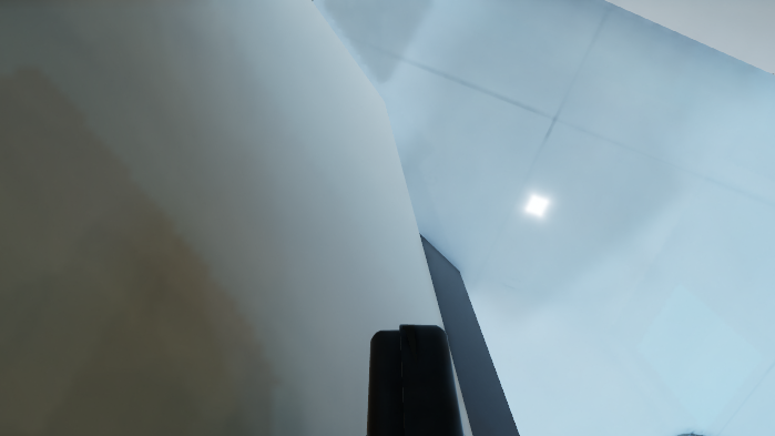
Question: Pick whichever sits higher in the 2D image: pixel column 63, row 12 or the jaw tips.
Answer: pixel column 63, row 12

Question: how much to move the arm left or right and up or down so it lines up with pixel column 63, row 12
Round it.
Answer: left by 6 centimetres; up by 5 centimetres

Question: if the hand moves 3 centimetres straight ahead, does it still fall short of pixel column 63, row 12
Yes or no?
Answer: yes

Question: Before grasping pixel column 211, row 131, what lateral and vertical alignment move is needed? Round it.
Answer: left by 4 centimetres; up by 2 centimetres

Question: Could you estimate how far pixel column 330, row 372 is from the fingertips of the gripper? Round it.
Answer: 3 centimetres

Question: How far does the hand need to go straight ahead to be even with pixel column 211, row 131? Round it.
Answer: 6 centimetres

